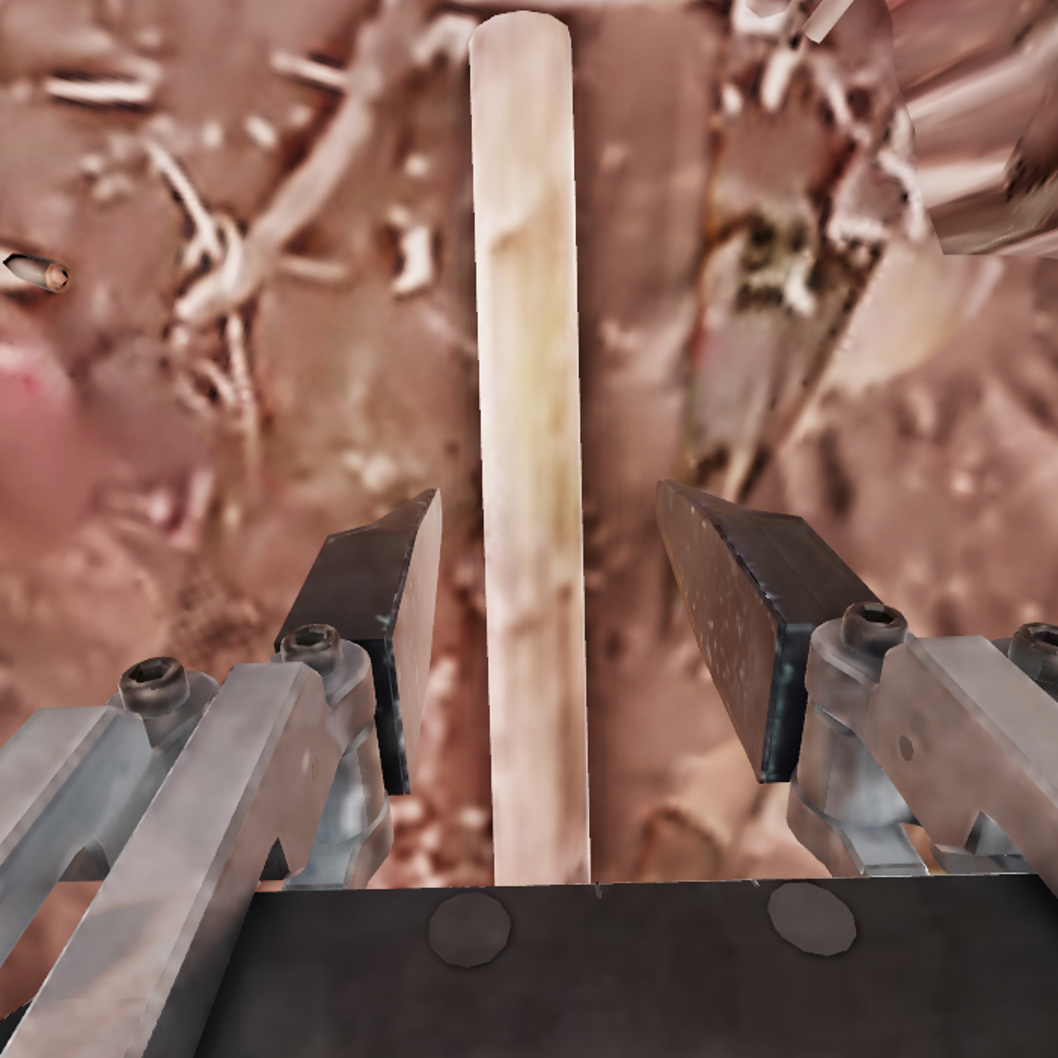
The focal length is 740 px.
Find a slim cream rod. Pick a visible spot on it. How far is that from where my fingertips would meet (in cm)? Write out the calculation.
Where the fingertips would meet: pixel (549, 498), depth ≈ 13.3 cm
Slim cream rod: pixel (543, 647), depth ≈ 13.1 cm
Ahead = object depth − fingertip depth = 13.1 − 13.3 = -0.2 cm
Right of the fingertips ≈ -0.1 cm
Down from the fingertips ≈ 2.6 cm
Straight-line distance = √(ahead² + right² + down²) = √((-0.2)² + (-0.1)² + 2.6²) = 2.6 cm
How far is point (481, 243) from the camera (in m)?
0.13
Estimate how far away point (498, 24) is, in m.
0.13
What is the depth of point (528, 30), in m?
0.12
